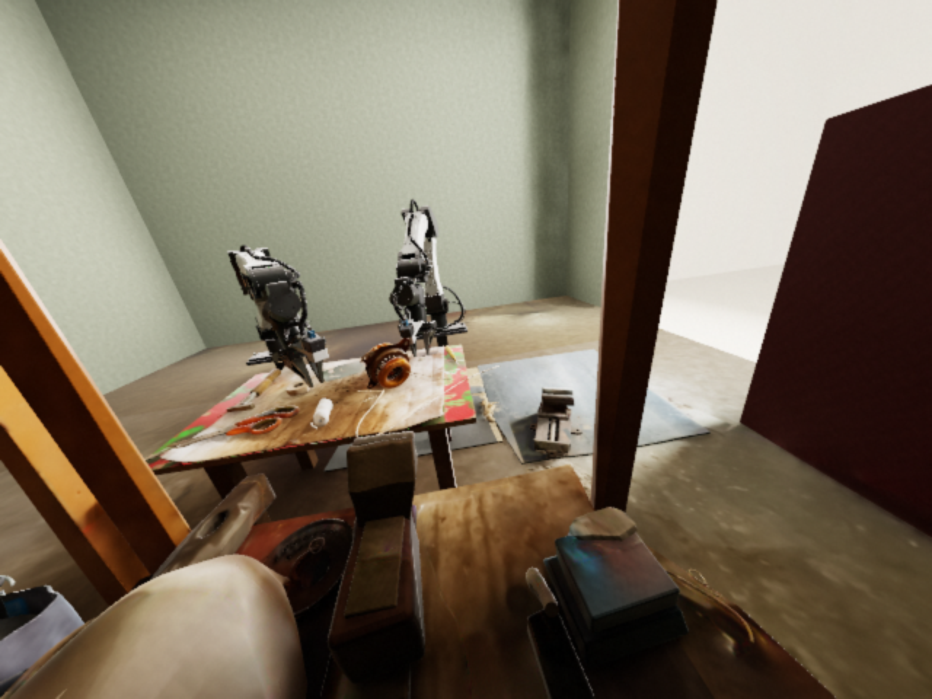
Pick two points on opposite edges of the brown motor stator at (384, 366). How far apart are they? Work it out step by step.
Real size ≈ 10.4 cm
Opposite edges: (365, 371), (409, 360)
Size in pixels = √((409 − 365)² + (371 − 360)²) = 45 px
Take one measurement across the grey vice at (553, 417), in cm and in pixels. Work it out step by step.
Real size ≈ 23.4 cm
Opposite edges: (547, 387), (561, 452)
Size in pixels = √((561 − 547)² + (452 − 387)²) = 66 px
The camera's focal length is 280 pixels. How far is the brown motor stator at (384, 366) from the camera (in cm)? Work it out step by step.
Depth = focal length × real size ÷ size in pixels = 280 × 10.4 ÷ 45 = 64.7 cm
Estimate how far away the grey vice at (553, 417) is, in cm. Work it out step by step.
Depth = focal length × real size ÷ size in pixels = 280 × 23.4 ÷ 66 = 99.3 cm
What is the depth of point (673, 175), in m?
0.268
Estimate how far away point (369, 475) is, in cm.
35.7
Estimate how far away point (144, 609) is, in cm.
27.1
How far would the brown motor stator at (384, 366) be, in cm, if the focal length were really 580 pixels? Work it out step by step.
Depth = focal length × real size ÷ size in pixels = 580 × 10.4 ÷ 45 = 134.0 cm
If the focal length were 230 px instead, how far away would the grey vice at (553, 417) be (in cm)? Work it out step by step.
Depth = focal length × real size ÷ size in pixels = 230 × 23.4 ÷ 66 = 81.5 cm
